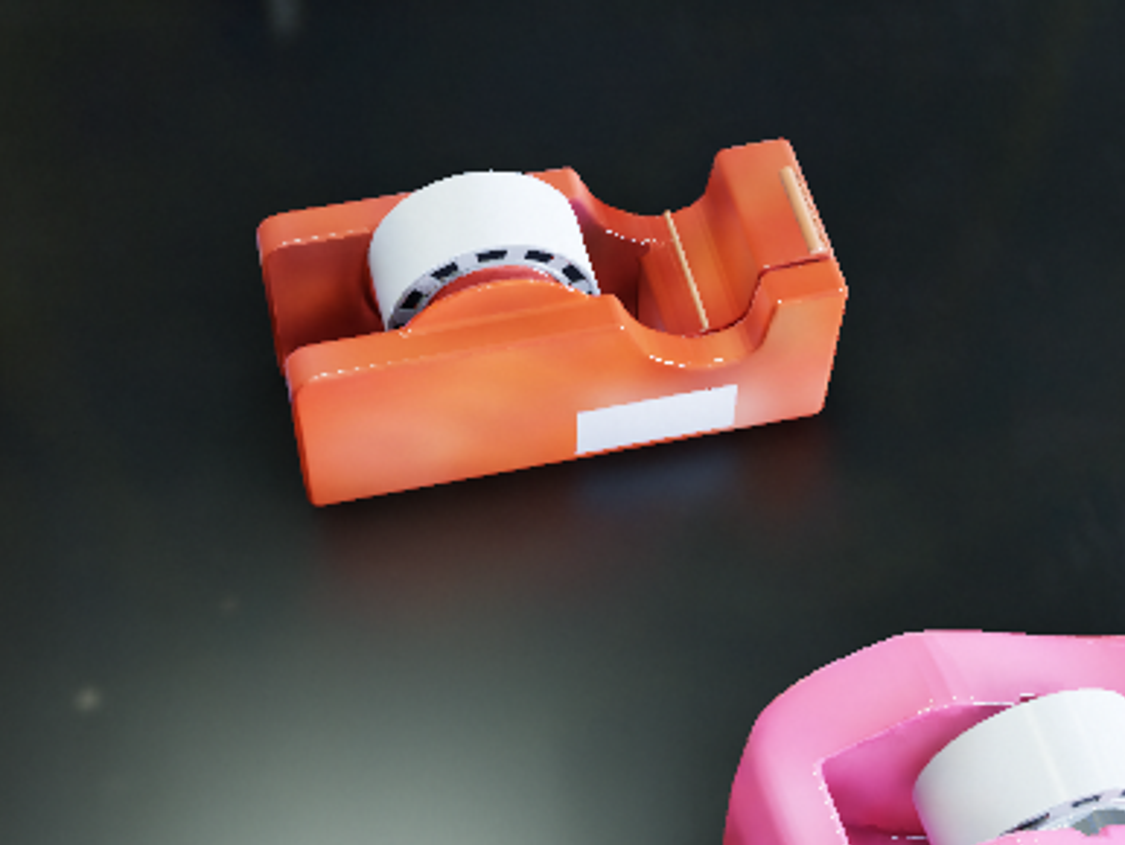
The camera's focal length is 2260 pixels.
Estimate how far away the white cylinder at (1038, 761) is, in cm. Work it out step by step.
True span ~ 1.7 cm
Endpoints: (1028, 699), (1049, 820)
Apparent span = sqrt((1049 - 1028)**2 + (820 - 699)**2) = 123 px
Depth = focal length * true span / apparent span = 2260 * 1.7 / 123 = 31.2 cm
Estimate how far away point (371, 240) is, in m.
0.374
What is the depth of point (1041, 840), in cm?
30.6
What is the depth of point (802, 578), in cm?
38.4
